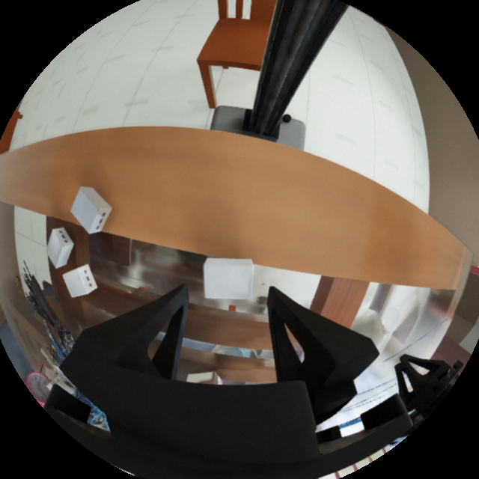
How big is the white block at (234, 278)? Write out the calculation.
Actual size ≈ 3.2 cm
Opposite edges: (203, 278), (252, 279)
Size in the image = √((252 - 203)² + (279 - 278)²) = 49 px
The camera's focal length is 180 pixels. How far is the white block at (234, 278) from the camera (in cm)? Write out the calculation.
Distance = focal length · actual size / size in the image = 180 · 3.2 / 49 = 11.8 cm
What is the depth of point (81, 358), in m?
0.03
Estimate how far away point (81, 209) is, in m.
0.10
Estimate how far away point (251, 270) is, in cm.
11.4
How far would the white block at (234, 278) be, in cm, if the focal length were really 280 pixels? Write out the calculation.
Distance = focal length · actual size / size in the image = 280 · 3.2 / 49 = 18.3 cm
